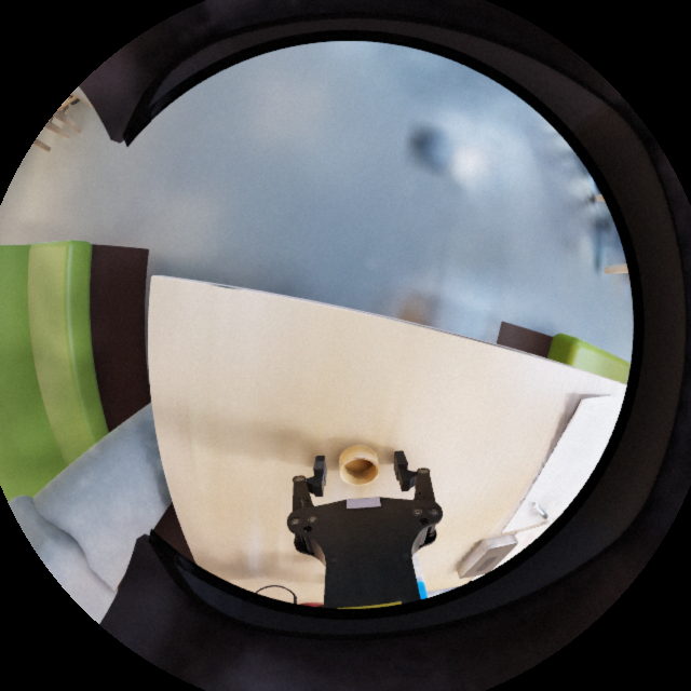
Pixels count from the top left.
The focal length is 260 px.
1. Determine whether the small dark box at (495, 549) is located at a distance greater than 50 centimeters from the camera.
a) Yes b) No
b)
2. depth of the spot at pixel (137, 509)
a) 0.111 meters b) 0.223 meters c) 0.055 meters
b)
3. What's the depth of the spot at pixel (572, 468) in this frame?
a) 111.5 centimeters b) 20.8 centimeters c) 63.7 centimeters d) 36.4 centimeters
b)
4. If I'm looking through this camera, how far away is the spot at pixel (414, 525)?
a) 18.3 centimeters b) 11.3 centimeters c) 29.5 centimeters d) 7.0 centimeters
b)
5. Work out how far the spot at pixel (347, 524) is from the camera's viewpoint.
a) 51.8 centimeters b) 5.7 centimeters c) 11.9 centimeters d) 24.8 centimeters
c)
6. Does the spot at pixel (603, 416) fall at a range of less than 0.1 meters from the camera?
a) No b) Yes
a)
